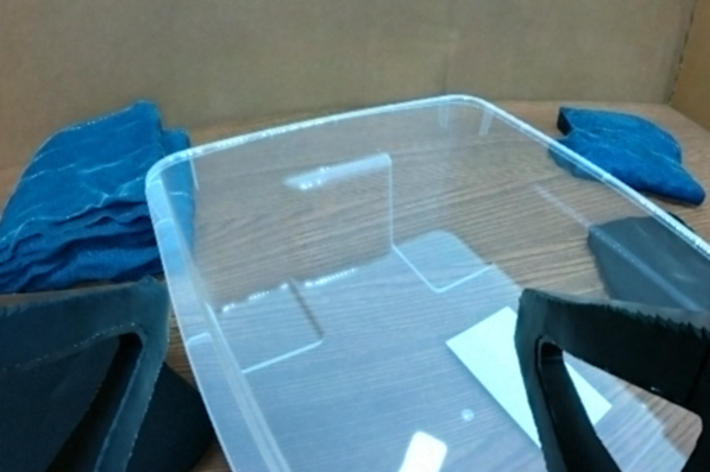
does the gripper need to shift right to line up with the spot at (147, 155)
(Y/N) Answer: N
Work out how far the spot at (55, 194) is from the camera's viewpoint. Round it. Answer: 0.36 m
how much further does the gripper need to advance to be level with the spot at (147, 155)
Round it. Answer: 0.34 m
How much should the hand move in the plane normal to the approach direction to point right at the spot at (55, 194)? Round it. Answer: 0.32 m left / 0.03 m down
